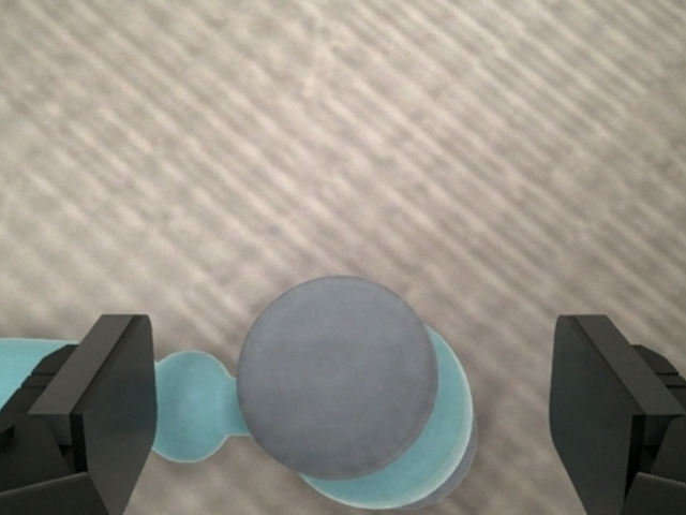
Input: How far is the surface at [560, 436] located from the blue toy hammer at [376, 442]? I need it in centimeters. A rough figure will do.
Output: About 3cm.
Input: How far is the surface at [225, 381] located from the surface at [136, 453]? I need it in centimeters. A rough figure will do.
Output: About 5cm.
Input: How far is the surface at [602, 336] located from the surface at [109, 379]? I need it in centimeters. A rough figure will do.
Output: About 7cm.
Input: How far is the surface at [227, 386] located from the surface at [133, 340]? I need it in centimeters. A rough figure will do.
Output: About 5cm.
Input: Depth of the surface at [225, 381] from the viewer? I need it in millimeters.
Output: About 182mm.
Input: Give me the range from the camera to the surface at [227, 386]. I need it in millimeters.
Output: About 180mm.
